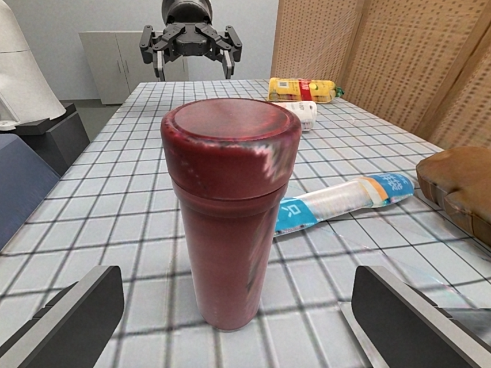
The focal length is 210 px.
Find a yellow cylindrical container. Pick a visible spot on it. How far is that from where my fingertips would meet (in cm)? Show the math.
Where the fingertips would meet: pixel (237, 276), depth ≈ 8.4 cm
Yellow cylindrical container: pixel (276, 91), depth ≈ 65.7 cm
Forward = object depth - fingertip depth = 65.7 - 8.4 = 57.3 cm
Right of the fingertips ≈ 15.1 cm
Down from the fingertips ≈ -32.2 cm
Distance = √(forward² + right² + down²) = √(57.3² + 15.1² + (-32.2)²) = 67.4 cm
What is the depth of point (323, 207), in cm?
24.9
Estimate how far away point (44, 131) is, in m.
0.50
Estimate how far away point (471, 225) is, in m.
0.23
